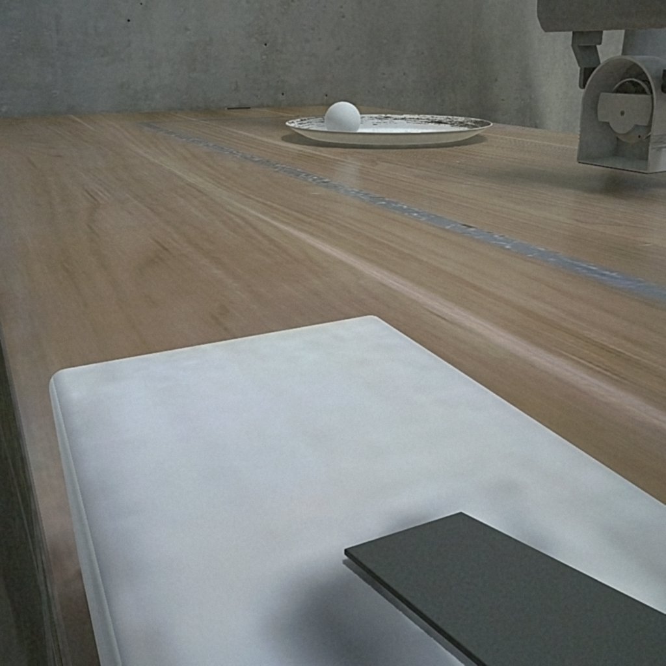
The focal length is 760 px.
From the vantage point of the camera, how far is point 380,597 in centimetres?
8.3

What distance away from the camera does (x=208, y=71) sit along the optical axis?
4.706ft

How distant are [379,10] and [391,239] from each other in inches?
49.21

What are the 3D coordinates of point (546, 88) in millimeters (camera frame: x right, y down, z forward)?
(494, -566, 1764)

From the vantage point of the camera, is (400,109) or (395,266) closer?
(395,266)

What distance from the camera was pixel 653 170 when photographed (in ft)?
1.947

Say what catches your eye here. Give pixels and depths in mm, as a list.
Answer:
- plate (397, 127): 1058 mm

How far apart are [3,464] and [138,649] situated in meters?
0.238

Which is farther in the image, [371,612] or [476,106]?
[476,106]

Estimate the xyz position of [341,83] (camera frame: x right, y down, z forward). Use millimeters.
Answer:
(17, -507, 1551)

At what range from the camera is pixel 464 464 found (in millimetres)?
109

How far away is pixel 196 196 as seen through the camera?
0.580 meters

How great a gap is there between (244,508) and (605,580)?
1.76 inches

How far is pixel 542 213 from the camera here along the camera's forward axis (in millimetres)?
516

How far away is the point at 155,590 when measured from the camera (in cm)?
8.5

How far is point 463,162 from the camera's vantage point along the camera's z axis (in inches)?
29.68

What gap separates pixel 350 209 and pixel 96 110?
99.9cm

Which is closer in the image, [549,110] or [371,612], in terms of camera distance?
[371,612]
